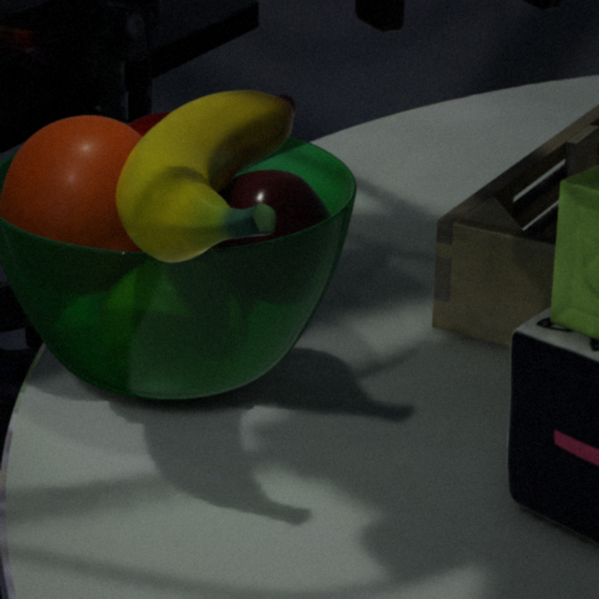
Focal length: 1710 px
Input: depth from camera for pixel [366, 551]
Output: 24 in
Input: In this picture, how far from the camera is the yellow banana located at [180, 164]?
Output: 25 in
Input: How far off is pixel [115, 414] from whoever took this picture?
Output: 27 in
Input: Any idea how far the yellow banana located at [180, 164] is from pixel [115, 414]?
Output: 5 in
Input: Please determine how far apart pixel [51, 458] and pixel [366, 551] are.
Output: 5 in
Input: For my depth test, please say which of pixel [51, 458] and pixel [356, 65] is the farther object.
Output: pixel [356, 65]
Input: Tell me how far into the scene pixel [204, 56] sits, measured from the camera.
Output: 79 in
